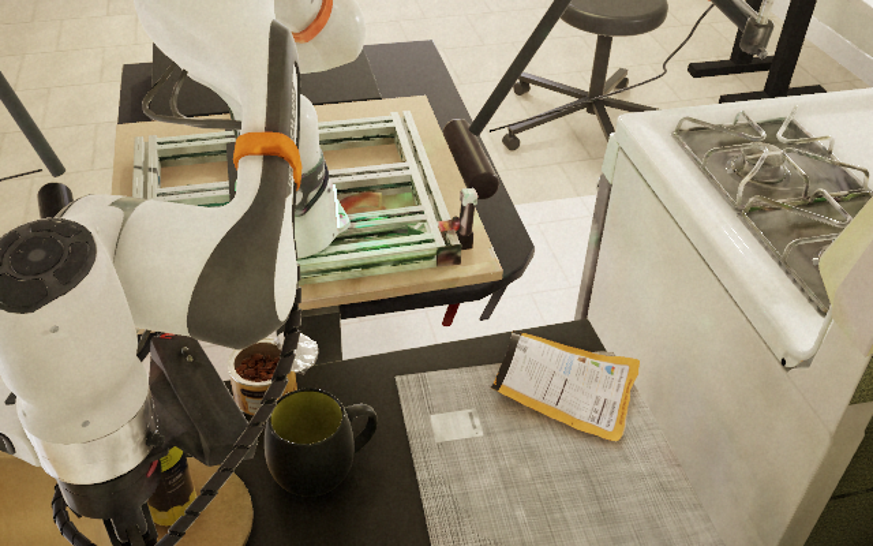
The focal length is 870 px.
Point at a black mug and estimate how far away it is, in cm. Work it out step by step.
Position in the image: (306, 430)
Edge pixels: (288, 491), (335, 397)
Size in pixels = sqrt((335 - 288)**2 + (491 - 397)**2) = 105 px
True size ~ 11.9 cm
Depth = focal length * true size / size in pixels = 870 * 11.9 / 105 = 98.6 cm
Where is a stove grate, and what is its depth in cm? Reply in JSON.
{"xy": [830, 152], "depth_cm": 133.5}
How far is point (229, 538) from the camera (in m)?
0.984
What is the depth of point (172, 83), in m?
1.878
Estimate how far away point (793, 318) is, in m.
1.042
